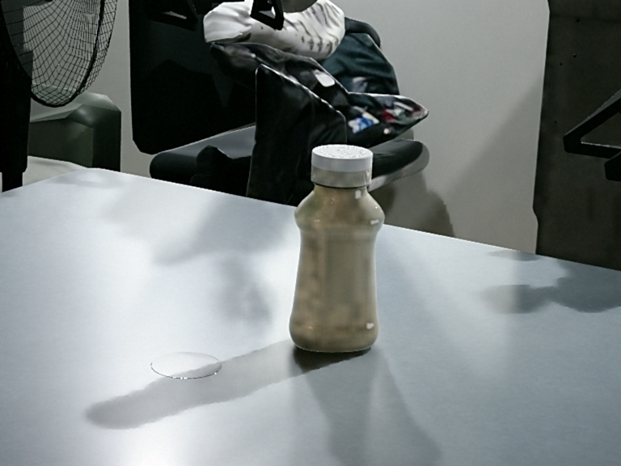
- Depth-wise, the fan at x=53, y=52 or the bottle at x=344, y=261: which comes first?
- the bottle
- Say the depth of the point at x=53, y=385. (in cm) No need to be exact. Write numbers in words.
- ninety centimetres
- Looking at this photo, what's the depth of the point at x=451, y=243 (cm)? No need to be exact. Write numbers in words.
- one hundred twenty-three centimetres
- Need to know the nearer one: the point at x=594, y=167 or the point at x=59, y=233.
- the point at x=59, y=233
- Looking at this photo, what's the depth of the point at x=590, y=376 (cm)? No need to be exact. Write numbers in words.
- ninety-five centimetres
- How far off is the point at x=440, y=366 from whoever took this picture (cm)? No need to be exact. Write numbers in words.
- ninety-six centimetres
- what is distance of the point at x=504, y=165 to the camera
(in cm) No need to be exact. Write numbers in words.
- three hundred seventeen centimetres
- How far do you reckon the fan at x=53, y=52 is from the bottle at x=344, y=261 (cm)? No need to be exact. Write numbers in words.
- one hundred forty-two centimetres
